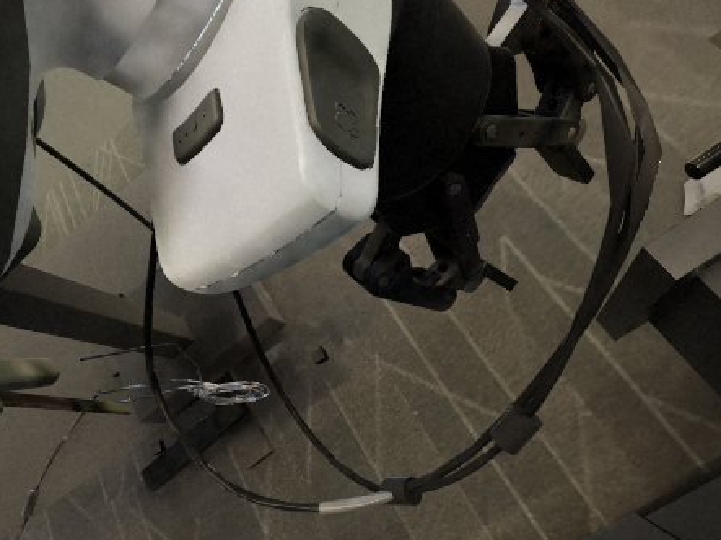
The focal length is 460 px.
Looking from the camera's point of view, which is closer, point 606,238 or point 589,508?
point 606,238

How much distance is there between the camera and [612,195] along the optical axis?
15.4 cm

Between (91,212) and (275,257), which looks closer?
(275,257)

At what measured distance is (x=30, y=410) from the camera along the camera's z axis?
135.2 centimetres

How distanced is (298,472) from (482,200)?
98.7 cm

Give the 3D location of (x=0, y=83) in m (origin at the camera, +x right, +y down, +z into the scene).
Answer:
(-0.067, -0.034, 0.085)

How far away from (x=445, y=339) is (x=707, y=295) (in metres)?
0.823

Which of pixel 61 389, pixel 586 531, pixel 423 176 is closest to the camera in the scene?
pixel 423 176

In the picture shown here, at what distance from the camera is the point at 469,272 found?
0.774 feet

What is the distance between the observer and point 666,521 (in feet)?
2.210

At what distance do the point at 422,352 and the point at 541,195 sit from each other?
0.446 metres

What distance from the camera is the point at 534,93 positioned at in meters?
1.178

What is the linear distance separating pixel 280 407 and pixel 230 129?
1.087 m

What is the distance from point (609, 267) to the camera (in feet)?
0.525

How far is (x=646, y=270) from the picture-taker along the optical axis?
0.227m

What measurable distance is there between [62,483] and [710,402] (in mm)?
1596

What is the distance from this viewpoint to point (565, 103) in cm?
22.6

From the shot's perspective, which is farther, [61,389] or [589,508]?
[61,389]

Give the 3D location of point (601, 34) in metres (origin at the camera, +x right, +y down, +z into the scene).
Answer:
(0.072, -0.070, 0.151)

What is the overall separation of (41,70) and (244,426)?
110.7 centimetres

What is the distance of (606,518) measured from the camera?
2.757ft

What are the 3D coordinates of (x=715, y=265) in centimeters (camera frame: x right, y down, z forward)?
(16.8, -0.1, 22.9)

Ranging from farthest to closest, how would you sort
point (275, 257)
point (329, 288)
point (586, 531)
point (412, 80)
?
point (329, 288)
point (586, 531)
point (412, 80)
point (275, 257)
